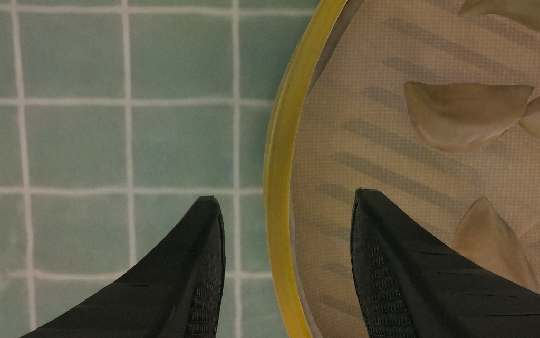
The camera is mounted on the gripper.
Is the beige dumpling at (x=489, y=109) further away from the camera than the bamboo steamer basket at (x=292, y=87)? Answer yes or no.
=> yes
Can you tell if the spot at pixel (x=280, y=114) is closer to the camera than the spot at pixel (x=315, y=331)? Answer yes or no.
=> yes
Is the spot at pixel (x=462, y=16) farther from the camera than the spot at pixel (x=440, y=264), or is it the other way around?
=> the spot at pixel (x=462, y=16)
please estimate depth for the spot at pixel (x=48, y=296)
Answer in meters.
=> approximately 0.210 meters
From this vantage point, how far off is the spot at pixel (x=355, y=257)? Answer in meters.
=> approximately 0.115 meters
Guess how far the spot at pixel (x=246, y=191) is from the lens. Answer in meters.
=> approximately 0.207 meters
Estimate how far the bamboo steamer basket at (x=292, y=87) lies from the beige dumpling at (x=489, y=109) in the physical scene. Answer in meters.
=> approximately 0.078 meters
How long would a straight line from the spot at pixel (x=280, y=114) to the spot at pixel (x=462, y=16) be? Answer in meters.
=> approximately 0.086 meters
